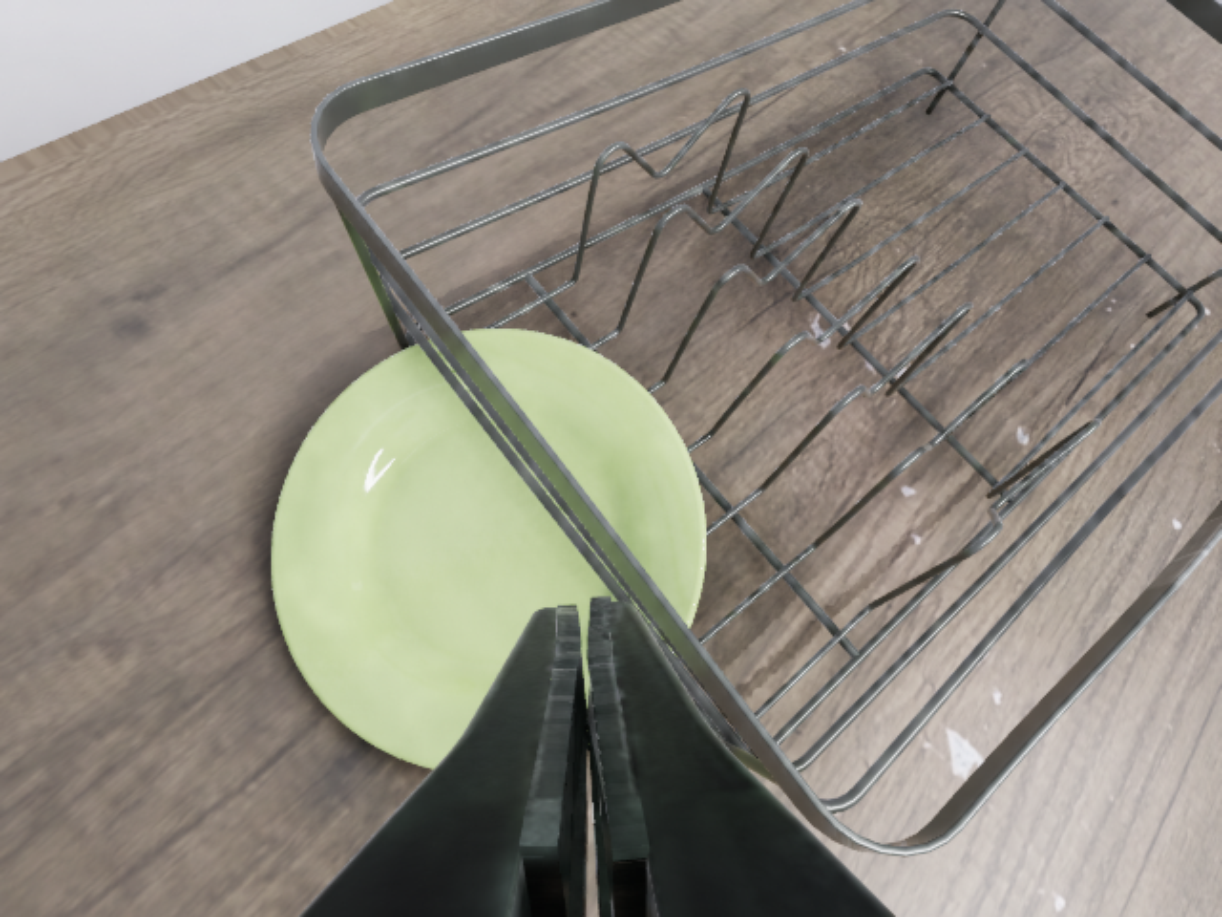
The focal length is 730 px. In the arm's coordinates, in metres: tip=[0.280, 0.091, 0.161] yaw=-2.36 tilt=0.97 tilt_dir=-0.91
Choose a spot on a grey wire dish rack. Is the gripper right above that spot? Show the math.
Grey wire dish rack: at (522, 41)
Spot straight below the gripper: (503, 731)
Gap right in the image ≈ -0.007 m (measured in the arm's xy plane; from this camera angle, the point appears right of the landing spot)
Gap up in the image ≈ 0.206 m
Image right, in the arm's axes = (cos(yaw), sin(yaw)) = (cos(-2.36), sin(-2.36)) = (-0.710, -0.704)
Image up, in the arm's axes = (-sin(yaw), cos(yaw)) = (0.704, -0.710)
Move = gap right * image right + gap up * image up = -0.007 * (-0.710, -0.704) + 0.206 * (0.704, -0.710) = (0.150, -0.141) m
New position = tip + move = (0.280, 0.091) + (0.150, -0.141) = (0.430, -0.050) m
Length of the move = sqrt(0.150^2 + (-0.141)^2) = 0.206 m
Lined up (within 0.02 m)? 0.206 >= 0.02, so no
